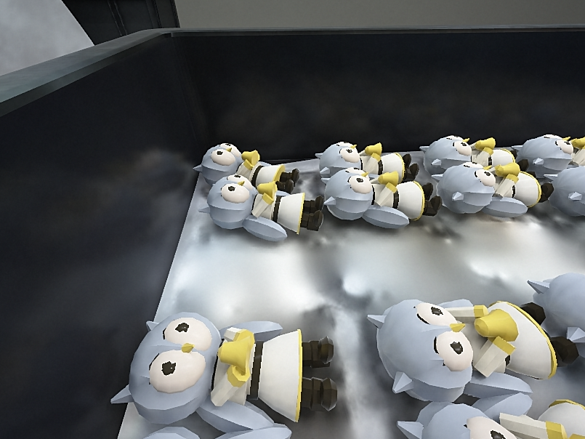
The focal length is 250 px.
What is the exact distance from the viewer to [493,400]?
73mm

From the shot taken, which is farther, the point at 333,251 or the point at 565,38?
the point at 565,38

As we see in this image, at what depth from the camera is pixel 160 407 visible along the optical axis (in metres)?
0.063

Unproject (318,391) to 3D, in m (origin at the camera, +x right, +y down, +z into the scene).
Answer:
(0.007, 0.049, 0.072)

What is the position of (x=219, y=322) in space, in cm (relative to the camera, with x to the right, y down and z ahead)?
(-2.9, 4.0, 9.8)

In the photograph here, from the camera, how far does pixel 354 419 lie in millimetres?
79

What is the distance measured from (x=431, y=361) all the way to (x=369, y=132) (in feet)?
0.510

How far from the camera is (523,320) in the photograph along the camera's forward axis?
83mm

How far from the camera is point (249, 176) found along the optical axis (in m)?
0.148

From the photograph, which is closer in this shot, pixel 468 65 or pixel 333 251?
pixel 333 251

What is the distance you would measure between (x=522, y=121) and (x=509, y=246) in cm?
11.9

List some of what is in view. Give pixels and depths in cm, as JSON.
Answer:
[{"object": "figurine", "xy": [433, 343], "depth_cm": 7.0}]

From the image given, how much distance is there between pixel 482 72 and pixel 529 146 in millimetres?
57

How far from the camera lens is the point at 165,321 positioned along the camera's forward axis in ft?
0.254

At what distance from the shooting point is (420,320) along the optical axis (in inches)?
2.97

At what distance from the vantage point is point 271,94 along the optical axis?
16.3cm

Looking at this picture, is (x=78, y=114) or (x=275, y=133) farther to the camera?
(x=275, y=133)

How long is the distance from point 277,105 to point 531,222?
0.540 ft
